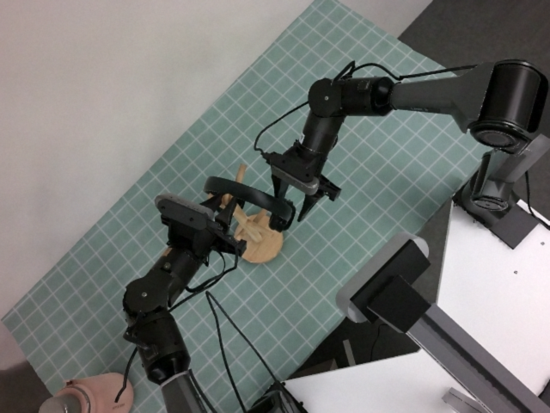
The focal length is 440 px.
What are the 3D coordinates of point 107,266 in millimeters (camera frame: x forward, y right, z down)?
(1094, -413, 148)

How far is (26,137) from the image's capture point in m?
0.789

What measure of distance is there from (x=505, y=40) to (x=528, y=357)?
1.523m

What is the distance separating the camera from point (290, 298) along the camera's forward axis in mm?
1004

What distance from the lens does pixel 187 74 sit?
3.306 feet

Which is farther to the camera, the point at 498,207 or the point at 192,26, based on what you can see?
the point at 192,26

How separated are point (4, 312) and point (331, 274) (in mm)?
807

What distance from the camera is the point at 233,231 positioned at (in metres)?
1.066

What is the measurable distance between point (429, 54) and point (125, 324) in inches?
64.63

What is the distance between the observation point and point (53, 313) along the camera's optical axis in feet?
3.556

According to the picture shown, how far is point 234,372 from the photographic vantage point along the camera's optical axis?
981 mm

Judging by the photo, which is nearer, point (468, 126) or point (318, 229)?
point (468, 126)

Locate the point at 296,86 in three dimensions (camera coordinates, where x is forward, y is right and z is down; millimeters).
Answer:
(1140, 56, -309)

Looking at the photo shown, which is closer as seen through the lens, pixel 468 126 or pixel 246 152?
pixel 468 126

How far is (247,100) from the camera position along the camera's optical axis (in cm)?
115.2

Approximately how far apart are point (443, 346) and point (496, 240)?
657 mm

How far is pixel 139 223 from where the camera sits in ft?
3.644
